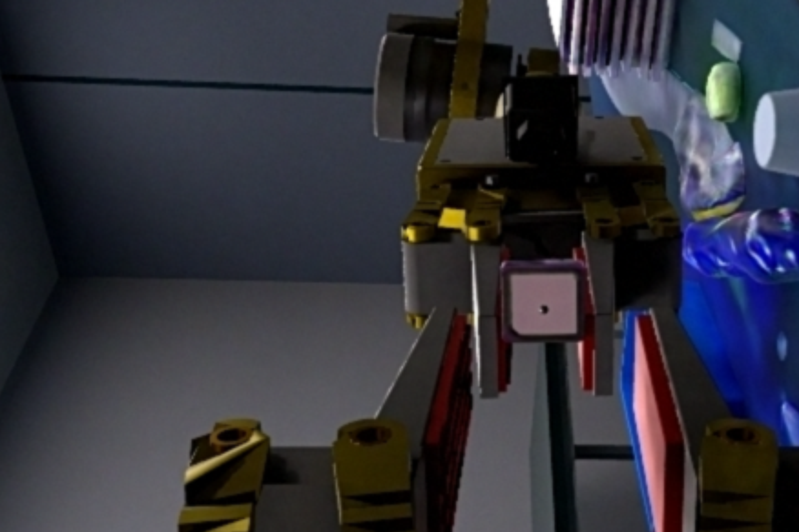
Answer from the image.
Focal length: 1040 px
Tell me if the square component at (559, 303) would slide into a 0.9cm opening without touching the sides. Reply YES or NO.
NO
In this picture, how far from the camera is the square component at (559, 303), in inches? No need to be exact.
10in
